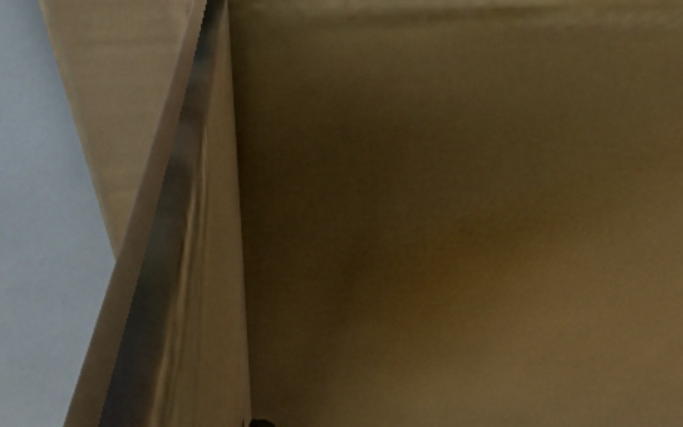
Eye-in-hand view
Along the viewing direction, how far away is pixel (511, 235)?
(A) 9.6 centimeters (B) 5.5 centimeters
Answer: (A)
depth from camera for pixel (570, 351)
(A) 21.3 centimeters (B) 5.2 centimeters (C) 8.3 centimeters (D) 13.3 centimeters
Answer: (D)
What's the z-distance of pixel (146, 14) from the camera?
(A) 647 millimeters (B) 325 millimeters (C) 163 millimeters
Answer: (C)
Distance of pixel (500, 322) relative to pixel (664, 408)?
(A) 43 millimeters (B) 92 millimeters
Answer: (B)
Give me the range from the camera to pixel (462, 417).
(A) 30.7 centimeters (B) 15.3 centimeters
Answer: (B)
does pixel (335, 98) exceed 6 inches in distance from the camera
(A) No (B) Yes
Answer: (A)
